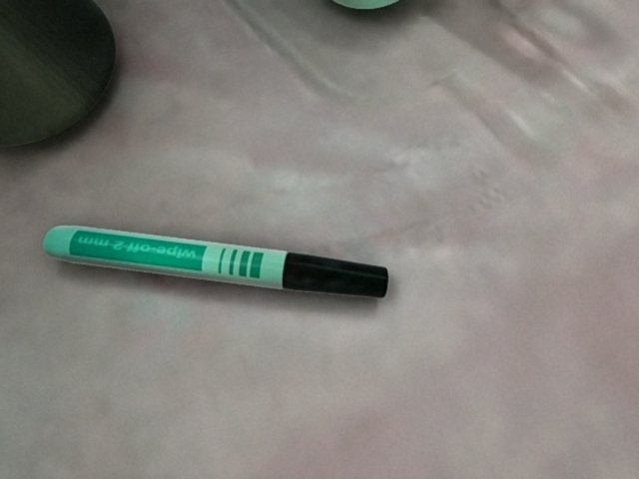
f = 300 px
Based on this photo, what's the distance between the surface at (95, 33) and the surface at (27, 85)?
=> 4.1 centimeters
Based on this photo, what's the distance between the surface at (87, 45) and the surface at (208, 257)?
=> 11.8 centimeters
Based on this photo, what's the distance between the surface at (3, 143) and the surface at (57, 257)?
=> 6.7 centimeters
